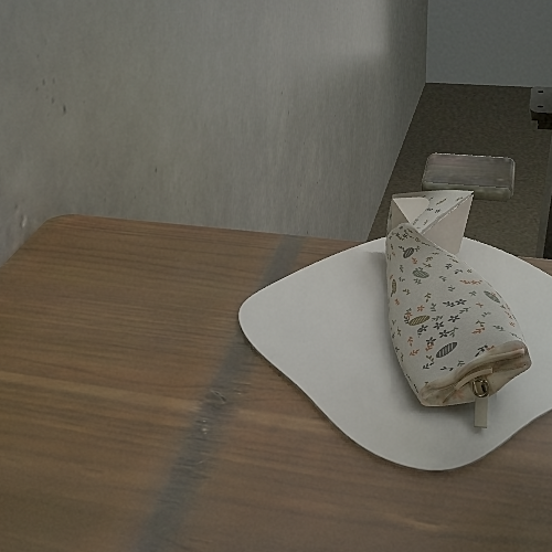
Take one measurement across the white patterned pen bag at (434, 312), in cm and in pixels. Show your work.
Actual span ≈ 7.7 cm
Edges: (389, 328), (496, 291)
Span in pixels = √((496 - 389)² + (328 - 291)²) = 113 px
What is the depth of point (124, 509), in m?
0.491
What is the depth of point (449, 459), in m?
0.502
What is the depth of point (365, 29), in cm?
208.8
